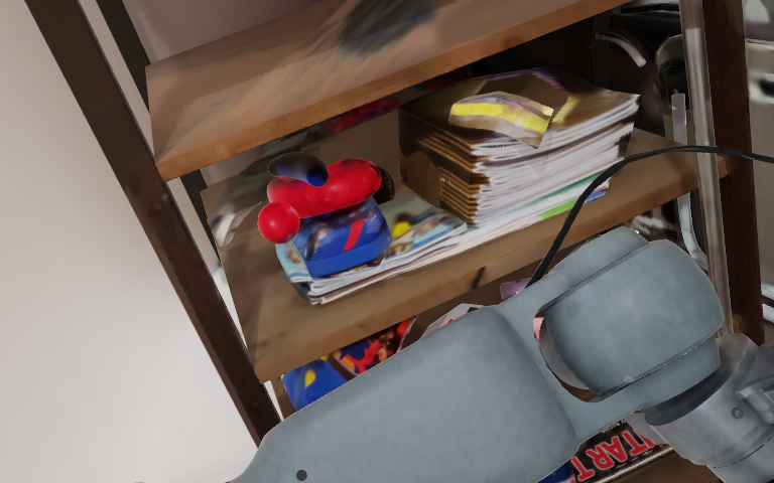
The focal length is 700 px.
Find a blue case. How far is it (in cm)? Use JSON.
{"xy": [345, 235], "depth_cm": 64.1}
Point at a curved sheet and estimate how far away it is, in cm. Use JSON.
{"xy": [502, 116], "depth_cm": 64.2}
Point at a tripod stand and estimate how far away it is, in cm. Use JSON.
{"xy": [699, 78], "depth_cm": 53.3}
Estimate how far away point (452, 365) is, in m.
0.376
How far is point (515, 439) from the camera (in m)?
0.364
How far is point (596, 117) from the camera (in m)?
0.652
